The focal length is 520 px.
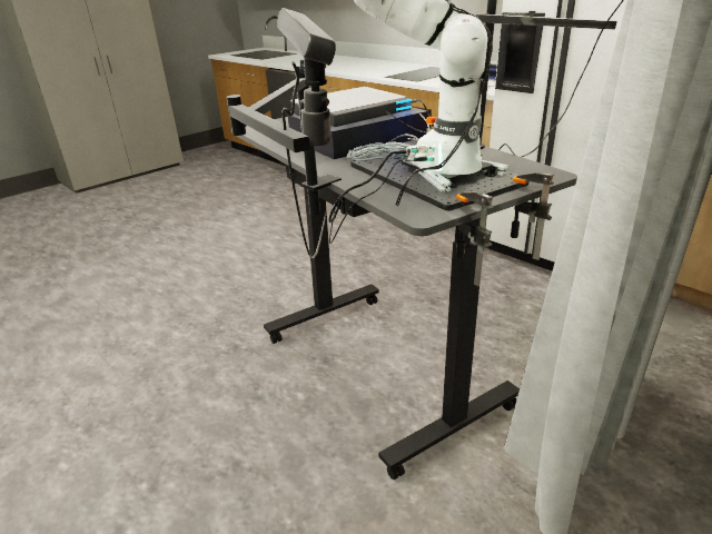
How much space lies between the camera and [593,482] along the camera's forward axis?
5.620ft

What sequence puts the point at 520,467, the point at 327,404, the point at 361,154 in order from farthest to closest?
1. the point at 327,404
2. the point at 520,467
3. the point at 361,154

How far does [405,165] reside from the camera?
1530mm

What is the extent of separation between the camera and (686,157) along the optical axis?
113.5 cm

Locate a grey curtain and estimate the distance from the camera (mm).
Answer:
(615,214), 1038 mm

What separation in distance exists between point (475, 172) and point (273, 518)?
48.54 inches

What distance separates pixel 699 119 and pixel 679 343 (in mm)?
1550

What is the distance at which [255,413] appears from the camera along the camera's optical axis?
2.067 m

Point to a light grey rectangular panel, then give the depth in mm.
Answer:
(373, 105), 1763 mm

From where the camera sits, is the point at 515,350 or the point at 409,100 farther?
the point at 515,350

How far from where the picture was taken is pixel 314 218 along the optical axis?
7.543 ft

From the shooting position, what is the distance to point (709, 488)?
5.477ft

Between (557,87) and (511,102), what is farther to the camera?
(511,102)

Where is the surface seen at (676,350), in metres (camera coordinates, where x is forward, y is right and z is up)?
(2.264, 1.392, -0.364)

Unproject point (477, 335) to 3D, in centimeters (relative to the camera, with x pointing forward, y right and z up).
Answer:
(243.3, 56.8, -31.9)

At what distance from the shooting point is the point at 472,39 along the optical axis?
120.0cm

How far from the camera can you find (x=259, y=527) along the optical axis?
5.352 feet

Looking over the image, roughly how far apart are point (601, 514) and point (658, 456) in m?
0.348

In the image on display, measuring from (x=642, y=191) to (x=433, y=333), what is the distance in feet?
4.873
